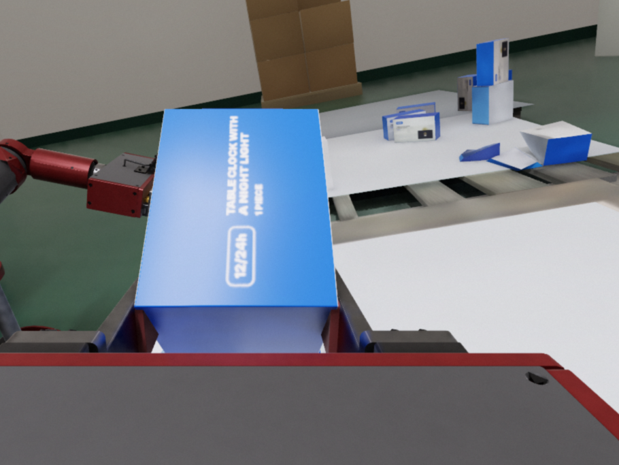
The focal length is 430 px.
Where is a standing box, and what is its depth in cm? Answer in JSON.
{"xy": [489, 109], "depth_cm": 172.8}
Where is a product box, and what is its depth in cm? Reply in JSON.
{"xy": [401, 125], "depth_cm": 173.0}
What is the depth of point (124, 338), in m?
0.140
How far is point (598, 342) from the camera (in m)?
0.539
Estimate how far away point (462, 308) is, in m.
0.657
